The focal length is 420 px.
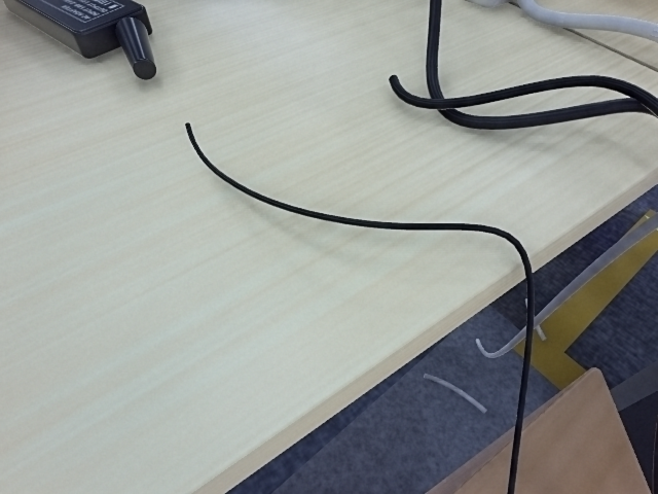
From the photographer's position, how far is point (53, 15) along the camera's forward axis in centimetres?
25.1

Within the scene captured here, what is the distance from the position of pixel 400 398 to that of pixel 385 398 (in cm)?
3.2

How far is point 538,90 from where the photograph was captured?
20.5 cm

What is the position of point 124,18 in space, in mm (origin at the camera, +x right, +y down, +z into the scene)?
(-120, -135, 250)

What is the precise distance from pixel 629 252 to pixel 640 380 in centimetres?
47.5

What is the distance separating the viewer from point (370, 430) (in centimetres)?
83.0

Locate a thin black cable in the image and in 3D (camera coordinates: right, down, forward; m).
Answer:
(342, 220), at (0.005, -0.010, 0.157)

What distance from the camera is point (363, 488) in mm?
770

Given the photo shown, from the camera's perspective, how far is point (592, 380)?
27.2cm

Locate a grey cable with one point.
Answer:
(630, 24)

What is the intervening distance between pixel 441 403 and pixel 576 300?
0.435m

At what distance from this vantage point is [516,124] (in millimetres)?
203

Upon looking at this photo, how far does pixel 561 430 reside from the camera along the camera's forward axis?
25.3 centimetres

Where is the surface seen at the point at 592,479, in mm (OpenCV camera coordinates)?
(148, 130, 238)

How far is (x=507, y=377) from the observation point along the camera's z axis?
0.896m

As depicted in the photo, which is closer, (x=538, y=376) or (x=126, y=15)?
(x=126, y=15)

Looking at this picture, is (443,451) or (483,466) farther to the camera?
(443,451)

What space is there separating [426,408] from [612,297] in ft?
1.792

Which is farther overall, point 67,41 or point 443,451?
point 443,451
